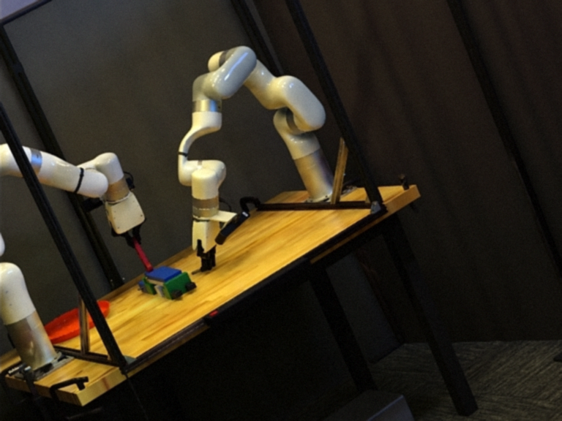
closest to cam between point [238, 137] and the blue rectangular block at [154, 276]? the blue rectangular block at [154, 276]
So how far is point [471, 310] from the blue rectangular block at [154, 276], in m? 1.27 m
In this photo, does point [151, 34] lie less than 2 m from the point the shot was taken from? no
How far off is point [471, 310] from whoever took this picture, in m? 4.92 m
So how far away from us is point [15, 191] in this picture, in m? 4.52 m
